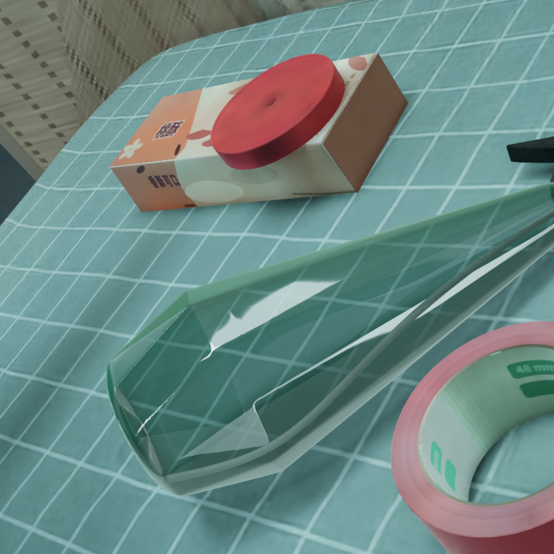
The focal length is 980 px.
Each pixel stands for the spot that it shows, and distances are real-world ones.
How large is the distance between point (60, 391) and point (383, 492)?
29.6 centimetres

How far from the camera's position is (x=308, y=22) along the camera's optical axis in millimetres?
863

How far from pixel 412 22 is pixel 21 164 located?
748 mm

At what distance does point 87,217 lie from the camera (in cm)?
83.7

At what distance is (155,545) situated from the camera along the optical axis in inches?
20.10

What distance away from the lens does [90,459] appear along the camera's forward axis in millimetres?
596

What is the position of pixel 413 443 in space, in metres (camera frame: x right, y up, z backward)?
(0.056, -0.068, -0.396)

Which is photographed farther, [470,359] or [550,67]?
[550,67]

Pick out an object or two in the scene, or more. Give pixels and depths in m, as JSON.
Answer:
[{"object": "green spray bottle", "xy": [236, 411], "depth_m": 0.435}, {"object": "red round lid", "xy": [301, 111], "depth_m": 0.618}]

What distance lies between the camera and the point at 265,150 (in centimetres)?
61.8

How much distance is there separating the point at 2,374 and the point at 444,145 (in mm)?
364

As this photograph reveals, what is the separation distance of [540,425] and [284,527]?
133mm

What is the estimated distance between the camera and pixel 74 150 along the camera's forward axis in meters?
0.959

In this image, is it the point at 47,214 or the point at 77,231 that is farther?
the point at 47,214

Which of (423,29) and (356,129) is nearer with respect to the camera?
(356,129)

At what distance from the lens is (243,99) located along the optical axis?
0.677 metres

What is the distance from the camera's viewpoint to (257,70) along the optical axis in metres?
0.852

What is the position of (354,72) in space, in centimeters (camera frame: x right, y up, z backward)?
(5.1, 13.5, -64.8)
